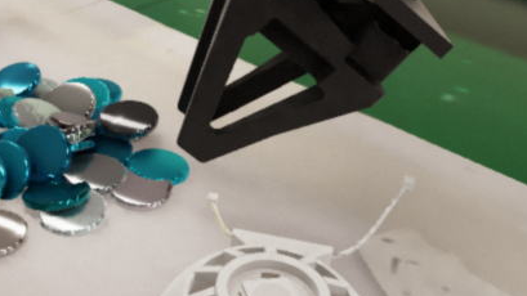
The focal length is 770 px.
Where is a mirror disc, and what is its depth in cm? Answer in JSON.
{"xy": [138, 164], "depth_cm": 33.4}
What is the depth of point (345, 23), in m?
0.289
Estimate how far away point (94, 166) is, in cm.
32.6
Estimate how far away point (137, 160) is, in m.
0.337
